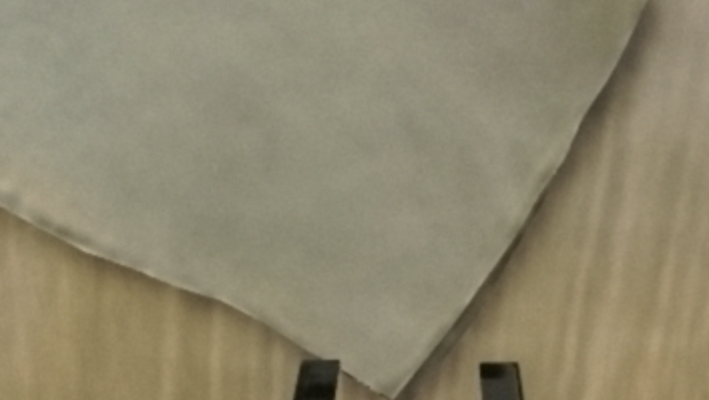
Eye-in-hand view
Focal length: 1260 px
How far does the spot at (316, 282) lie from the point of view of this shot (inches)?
I'd estimate 10.6 in.
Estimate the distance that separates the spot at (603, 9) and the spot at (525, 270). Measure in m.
About 0.059 m, straight-line.
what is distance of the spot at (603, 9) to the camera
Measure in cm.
24.2 cm or so.
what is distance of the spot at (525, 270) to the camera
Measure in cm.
About 26.8 cm from the camera.
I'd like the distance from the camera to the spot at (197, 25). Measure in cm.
25.3 cm or so.
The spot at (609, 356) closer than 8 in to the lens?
no
